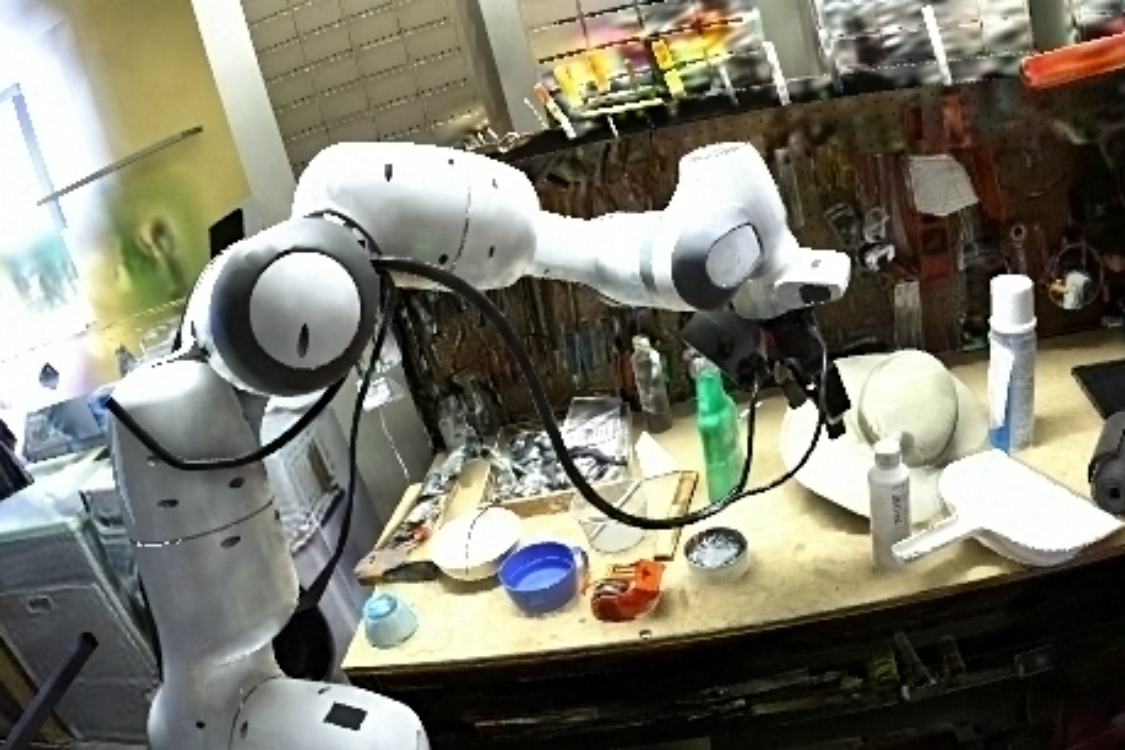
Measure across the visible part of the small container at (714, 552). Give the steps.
True size ≈ 8.3 cm
Edge pixels: (686, 560), (747, 551)
Size in the image = √((747 − 686)² + (560 − 551)²) = 62 px
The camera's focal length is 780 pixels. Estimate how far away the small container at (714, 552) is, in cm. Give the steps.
Distance = focal length × true size ÷ size in the image = 780 × 8.3 ÷ 62 = 104.4 cm
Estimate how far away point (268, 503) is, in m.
0.50
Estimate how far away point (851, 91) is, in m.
0.97
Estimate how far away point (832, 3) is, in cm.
92.7
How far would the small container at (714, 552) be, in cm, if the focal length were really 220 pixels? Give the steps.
Distance = focal length × true size ÷ size in the image = 220 × 8.3 ÷ 62 = 29.5 cm
